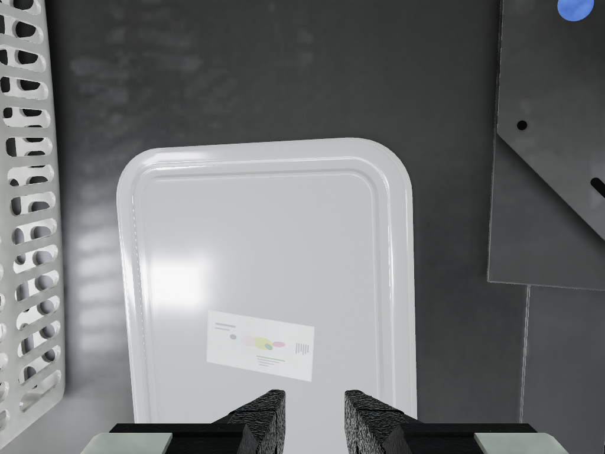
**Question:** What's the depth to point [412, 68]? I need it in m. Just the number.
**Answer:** 0.255

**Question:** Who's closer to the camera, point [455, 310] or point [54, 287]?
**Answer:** point [455, 310]

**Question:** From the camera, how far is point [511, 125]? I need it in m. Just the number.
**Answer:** 0.230

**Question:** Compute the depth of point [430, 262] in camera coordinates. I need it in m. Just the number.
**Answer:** 0.264

